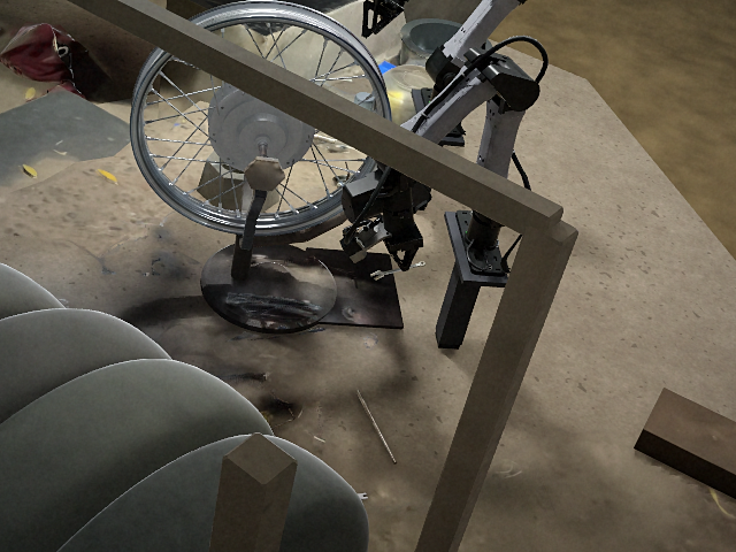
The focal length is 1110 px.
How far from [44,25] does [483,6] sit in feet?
4.93

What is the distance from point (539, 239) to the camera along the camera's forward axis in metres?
0.82

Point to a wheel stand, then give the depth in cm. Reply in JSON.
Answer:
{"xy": [263, 291], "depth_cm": 236.5}

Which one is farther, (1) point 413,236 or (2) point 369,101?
(2) point 369,101

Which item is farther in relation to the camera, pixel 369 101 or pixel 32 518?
pixel 369 101

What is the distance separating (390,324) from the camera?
7.846 feet

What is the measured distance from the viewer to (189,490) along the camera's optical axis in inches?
37.39

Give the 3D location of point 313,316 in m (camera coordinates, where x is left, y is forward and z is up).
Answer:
(0.116, 2.346, -0.087)

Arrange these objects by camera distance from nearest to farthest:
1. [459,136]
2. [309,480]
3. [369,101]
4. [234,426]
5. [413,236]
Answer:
[309,480] < [234,426] < [413,236] < [459,136] < [369,101]

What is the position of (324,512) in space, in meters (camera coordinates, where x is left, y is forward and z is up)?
(0.040, 1.033, -0.221)

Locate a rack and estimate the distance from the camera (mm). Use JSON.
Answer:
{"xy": [449, 174], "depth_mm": 845}

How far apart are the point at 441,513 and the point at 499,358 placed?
20.2cm

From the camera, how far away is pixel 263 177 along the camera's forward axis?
6.638 ft

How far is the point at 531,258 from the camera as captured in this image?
0.84 meters

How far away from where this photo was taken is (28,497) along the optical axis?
925 millimetres

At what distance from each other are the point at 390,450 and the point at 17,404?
119.5 cm

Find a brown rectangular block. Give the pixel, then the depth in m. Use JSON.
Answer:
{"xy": [699, 451], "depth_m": 2.191}

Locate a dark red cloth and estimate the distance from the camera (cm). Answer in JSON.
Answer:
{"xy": [27, 46], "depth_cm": 332.5}

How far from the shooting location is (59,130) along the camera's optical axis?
298.5 cm

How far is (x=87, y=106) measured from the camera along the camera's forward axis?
309.9 cm

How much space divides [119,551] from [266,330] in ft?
4.64
